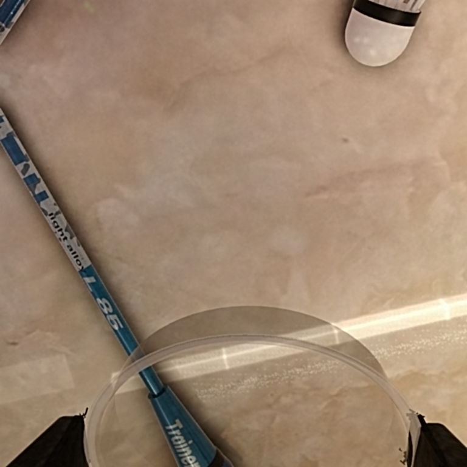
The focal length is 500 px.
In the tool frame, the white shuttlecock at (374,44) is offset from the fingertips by 0.046 m to the right, 0.051 m up and 0.146 m forward.
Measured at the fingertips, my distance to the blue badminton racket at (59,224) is 0.150 m.
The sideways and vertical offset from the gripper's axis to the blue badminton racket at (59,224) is 0.084 m to the left and 0.019 m down.
